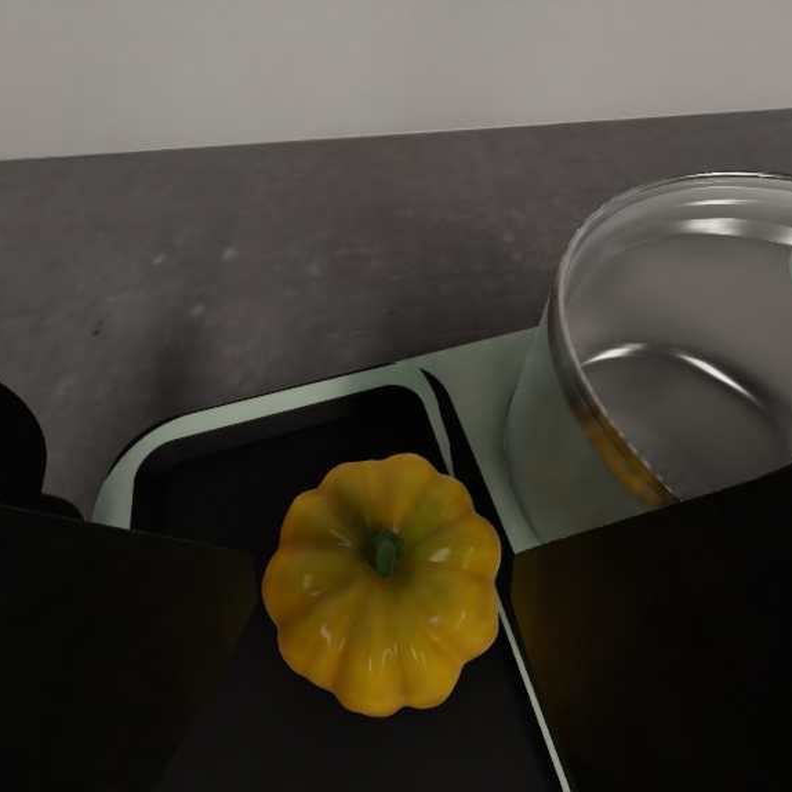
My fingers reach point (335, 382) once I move 1.4 inches left, 0.4 inches up and 5.2 inches forward.
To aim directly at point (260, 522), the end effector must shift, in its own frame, down.
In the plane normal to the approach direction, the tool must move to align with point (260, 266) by 5.1 inches left and 3.0 inches up.
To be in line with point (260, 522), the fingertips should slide 2.6 inches left.
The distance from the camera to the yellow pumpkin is 3.9 inches.
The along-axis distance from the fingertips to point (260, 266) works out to 11.3 inches.
